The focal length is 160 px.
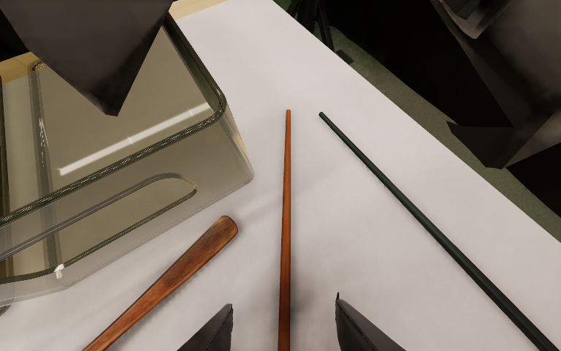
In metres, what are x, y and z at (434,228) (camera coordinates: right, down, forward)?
(0.106, 0.036, 0.112)

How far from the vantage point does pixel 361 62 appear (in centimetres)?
105.4

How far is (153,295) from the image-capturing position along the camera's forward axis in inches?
3.94

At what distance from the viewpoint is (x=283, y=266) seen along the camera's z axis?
0.106m

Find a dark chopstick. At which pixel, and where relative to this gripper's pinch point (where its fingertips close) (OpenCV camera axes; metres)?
(510, 307), offset (0.133, 0.011, 0.017)

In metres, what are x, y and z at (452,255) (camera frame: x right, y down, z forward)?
(0.114, 0.053, 0.109)

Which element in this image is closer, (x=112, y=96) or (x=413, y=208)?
(x=112, y=96)

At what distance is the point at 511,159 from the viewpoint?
0.011m

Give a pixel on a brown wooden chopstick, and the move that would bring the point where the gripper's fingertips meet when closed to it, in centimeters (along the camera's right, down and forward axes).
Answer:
(283,316), offset (0.0, 1.6, 1.7)

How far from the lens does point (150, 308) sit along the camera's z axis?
98 millimetres

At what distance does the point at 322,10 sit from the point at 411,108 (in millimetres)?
731

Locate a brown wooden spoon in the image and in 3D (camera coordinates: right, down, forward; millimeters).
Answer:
(188,261), at (-61, 57, 108)

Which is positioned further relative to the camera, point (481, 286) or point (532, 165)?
point (532, 165)

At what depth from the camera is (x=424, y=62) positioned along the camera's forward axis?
84.5cm

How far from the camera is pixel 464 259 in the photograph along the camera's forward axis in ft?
0.345

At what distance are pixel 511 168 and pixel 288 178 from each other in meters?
1.256

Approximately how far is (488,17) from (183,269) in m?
0.142

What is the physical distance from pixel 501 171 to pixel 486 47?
129.5 centimetres

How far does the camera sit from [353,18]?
1.026m
